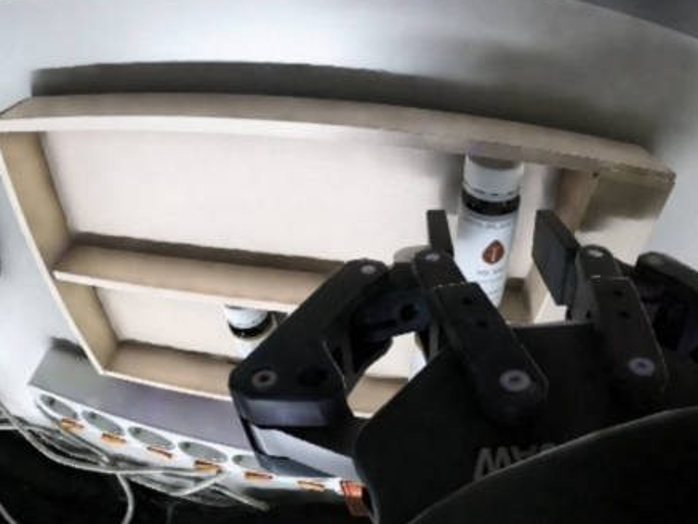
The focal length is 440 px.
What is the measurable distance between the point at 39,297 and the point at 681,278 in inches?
14.21

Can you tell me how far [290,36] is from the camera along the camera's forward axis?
144mm

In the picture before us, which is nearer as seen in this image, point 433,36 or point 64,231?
point 433,36

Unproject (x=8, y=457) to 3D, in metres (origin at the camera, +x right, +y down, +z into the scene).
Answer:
(-0.516, 0.293, 0.484)

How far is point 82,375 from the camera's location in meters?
0.294

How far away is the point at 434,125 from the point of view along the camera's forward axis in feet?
0.464

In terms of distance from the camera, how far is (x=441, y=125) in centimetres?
14.2

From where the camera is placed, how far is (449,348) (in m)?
0.093

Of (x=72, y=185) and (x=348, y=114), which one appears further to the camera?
(x=72, y=185)

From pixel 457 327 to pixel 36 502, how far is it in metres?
0.700

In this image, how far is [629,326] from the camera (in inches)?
3.14

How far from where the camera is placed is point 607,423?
0.218 ft

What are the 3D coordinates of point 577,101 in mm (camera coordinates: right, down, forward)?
(87, -62, 147)

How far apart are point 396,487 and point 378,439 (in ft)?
0.036

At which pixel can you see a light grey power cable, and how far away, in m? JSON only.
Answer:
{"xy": [108, 468], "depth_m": 0.450}

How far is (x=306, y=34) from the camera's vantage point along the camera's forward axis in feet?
0.470

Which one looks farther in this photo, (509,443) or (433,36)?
(433,36)
